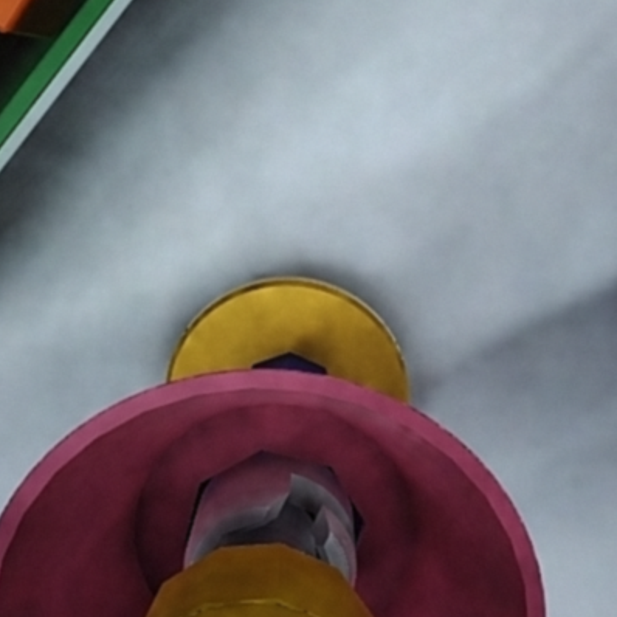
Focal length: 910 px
[request] Let me know the depth of the spot at column 569, row 292.
[reply] about 19.7 centimeters
[request] Let me know the depth of the spot at column 89, row 247.
[reply] about 19.6 centimeters
[request] Let me know the depth of the spot at column 382, row 484.
[reply] about 13.7 centimeters
[request] Let me know the depth of the spot at column 445, row 89.
[reply] about 18.7 centimeters
[request] Let me know the depth of the spot at column 475, row 158.
[reply] about 19.0 centimeters
[request] Let me know the depth of the spot at column 541, row 78.
[reply] about 18.6 centimeters
[request] is the camera less than 20 centimeters away from the spot at column 41, row 579
Answer yes or no.
[reply] yes
[request] In the actual world, the spot at column 89, row 247 is how far from the spot at column 475, row 158?
[reply] about 8.3 centimeters
